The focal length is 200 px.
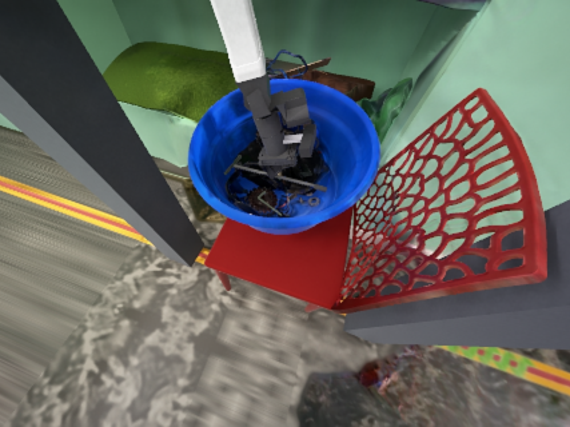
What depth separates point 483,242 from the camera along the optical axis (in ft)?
1.384

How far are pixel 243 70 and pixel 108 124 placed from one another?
334 millimetres

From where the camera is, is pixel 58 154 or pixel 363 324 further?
pixel 363 324

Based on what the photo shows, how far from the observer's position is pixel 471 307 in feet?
1.306

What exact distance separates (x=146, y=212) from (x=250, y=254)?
354 mm

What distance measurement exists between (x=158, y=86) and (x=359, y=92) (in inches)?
32.85

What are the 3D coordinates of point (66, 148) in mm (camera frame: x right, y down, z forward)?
(-451, -133, 386)

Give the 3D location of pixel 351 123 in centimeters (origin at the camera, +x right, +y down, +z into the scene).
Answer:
(18.7, -26.4, 61.2)

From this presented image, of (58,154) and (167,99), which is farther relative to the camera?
(167,99)

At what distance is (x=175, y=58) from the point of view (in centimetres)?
92.2

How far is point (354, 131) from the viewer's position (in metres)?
0.612

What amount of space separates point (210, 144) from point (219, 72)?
0.520 metres

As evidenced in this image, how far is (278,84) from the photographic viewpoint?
2.051 feet

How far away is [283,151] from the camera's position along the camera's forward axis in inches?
20.18

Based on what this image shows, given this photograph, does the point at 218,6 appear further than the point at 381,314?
No

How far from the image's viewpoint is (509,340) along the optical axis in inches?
16.73

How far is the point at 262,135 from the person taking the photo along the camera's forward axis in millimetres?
474
